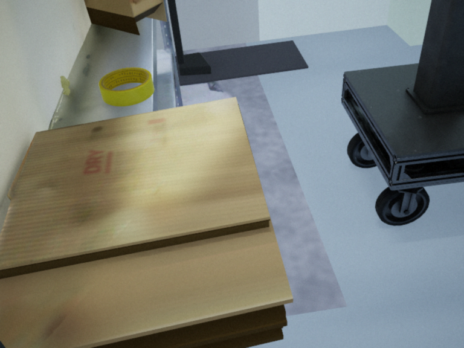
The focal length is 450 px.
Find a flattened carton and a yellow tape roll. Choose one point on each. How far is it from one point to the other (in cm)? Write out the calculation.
Flattened carton: at (139, 287), depth ~ 44.2 cm
Yellow tape roll: at (121, 79), depth ~ 87.5 cm
Gap in the image plane ~ 32.2 cm
Depth gap = 87.5 - 44.2 = 43.3 cm
Distance = sqrt(gap in the image plane**2 + depth gap**2) = sqrt(32.2**2 + 43.3**2) = 54.0 cm
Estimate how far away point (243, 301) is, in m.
0.421
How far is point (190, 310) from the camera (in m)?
0.418
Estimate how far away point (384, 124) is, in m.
1.482
